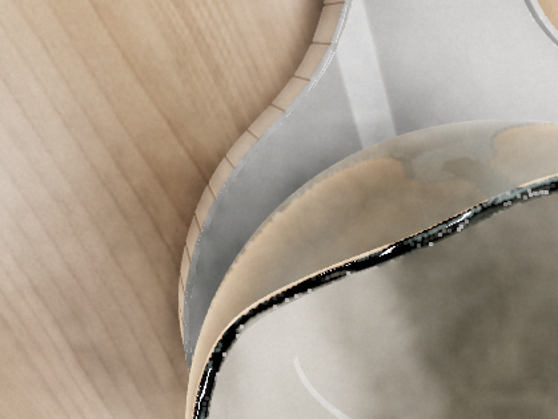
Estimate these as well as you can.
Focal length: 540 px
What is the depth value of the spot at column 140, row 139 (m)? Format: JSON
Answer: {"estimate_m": 0.15}
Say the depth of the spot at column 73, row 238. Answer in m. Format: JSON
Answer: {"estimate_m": 0.16}
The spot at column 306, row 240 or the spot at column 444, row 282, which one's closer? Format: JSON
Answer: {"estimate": "spot at column 306, row 240"}
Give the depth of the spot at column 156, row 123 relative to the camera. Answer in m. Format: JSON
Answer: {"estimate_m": 0.15}
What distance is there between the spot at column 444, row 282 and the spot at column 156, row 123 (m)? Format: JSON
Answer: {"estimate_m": 0.10}
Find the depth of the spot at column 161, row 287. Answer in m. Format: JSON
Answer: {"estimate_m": 0.17}
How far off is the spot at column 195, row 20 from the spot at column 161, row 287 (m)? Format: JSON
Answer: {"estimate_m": 0.08}
